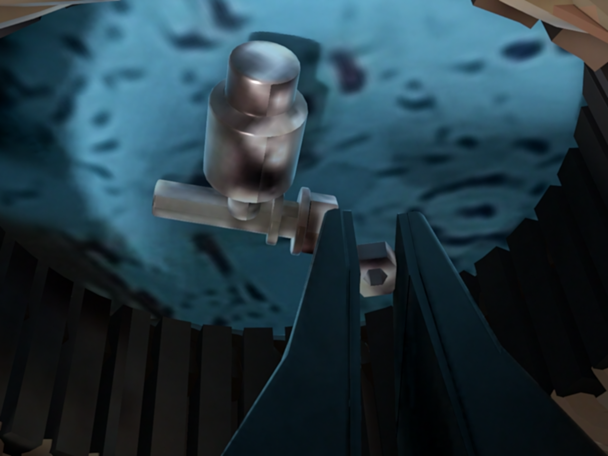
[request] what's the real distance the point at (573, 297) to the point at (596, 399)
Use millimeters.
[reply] around 13 mm
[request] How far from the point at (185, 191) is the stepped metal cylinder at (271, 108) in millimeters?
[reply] around 23 mm
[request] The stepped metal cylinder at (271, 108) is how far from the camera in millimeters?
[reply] around 80 mm
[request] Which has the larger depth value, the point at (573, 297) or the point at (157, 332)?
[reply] the point at (157, 332)
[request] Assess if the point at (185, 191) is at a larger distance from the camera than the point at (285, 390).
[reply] yes
